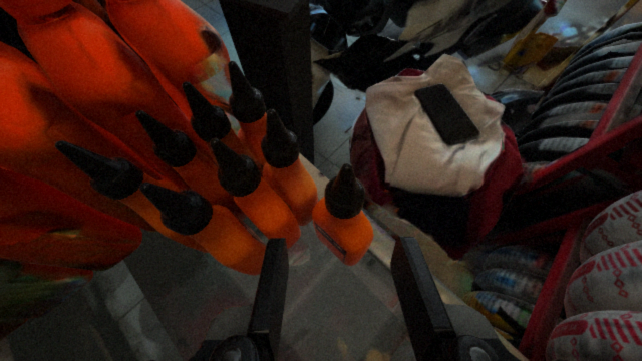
Q1. How much is the distance from the small orange bottle @ 194,223 to the cream cloth @ 388,119?
A1. 46.2 cm

Q2. Edge to edge, how wide is the cream cloth @ 388,119?
A2. 28.5 cm

Q3. distance camera the cream cloth @ 388,119
A3. 51.1 cm

Q4. Quick one: depth of the small orange bottle @ 194,223?
A4. 13.8 cm

